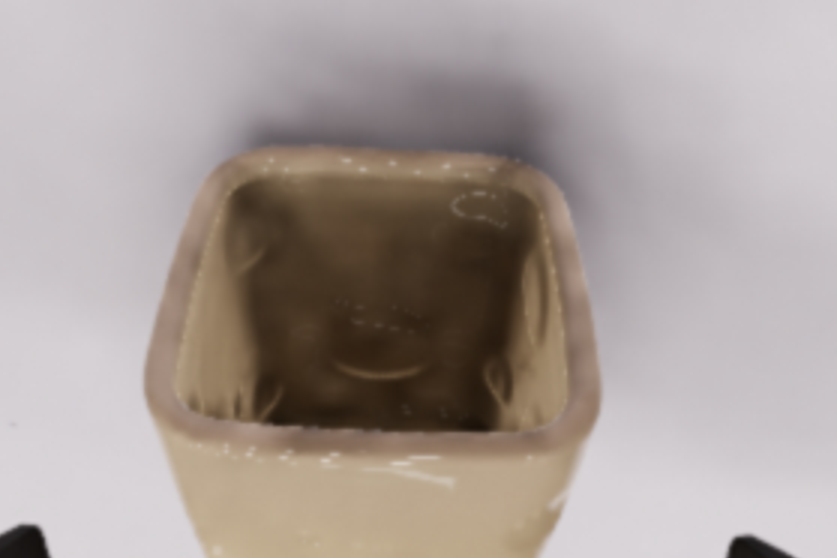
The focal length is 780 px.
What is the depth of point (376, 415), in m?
0.25
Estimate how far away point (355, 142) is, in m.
0.18
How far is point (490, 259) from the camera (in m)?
0.20
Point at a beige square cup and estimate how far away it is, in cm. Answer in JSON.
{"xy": [406, 379], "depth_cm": 23.8}
